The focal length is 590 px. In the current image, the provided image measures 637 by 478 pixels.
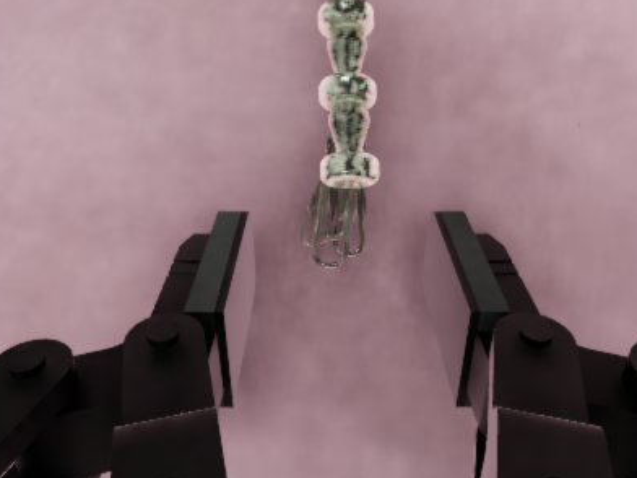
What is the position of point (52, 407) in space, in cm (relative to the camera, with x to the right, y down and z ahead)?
(-3.7, 2.3, 8.3)

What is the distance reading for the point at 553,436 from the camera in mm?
69

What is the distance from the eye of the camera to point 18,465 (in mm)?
90

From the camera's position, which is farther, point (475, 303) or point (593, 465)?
point (475, 303)

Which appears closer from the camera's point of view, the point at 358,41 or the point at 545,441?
the point at 545,441

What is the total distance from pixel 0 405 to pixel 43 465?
0.047 feet

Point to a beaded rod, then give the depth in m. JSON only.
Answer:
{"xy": [346, 21], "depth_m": 0.116}

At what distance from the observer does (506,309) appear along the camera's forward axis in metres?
0.098

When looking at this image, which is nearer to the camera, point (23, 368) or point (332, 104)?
point (23, 368)

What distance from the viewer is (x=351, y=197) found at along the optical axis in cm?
12.3

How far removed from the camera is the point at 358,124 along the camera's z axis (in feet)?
0.371

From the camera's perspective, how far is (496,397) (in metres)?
0.080

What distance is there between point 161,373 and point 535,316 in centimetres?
5.8

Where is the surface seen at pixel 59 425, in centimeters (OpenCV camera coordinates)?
(-3.7, 2.6, 8.5)

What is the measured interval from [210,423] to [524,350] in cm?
4.7

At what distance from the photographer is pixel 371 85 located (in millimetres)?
114

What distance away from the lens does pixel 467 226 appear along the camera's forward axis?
0.120 m
